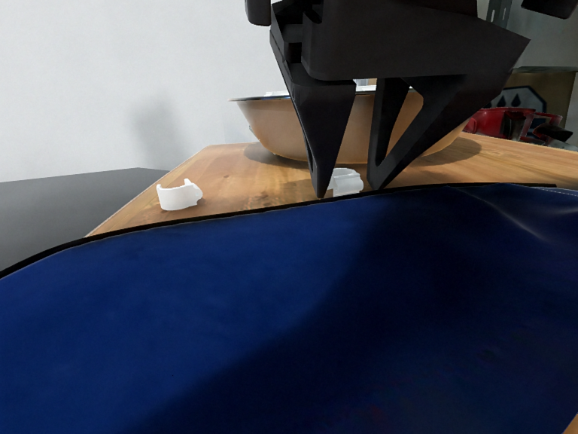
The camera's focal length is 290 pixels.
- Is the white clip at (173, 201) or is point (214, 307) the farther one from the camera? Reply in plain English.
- The white clip at (173, 201) sits farther back.
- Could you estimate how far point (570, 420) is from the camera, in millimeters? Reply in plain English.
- I'd say 47 mm.
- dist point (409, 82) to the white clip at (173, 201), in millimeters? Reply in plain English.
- Looks like 129 mm.
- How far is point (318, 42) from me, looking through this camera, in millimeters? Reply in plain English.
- 81 mm or so.
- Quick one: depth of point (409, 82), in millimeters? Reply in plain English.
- It's roughly 124 mm from the lens.
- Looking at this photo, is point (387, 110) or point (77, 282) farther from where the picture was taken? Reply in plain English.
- I think point (387, 110).
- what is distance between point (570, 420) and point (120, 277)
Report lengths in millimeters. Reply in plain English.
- The distance is about 103 mm.
